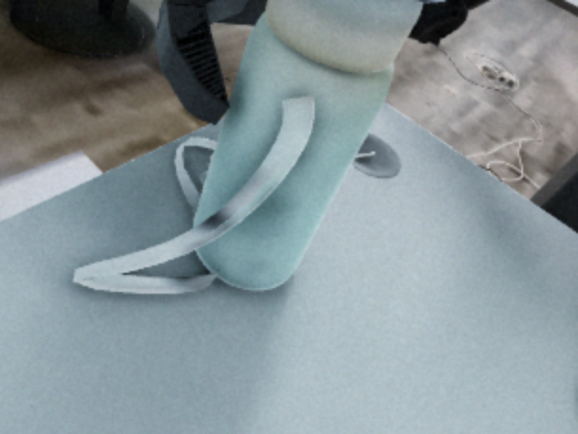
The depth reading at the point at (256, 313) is 12.6 inches.
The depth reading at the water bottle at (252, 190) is 9.3 inches.
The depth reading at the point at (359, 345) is 13.2 inches.
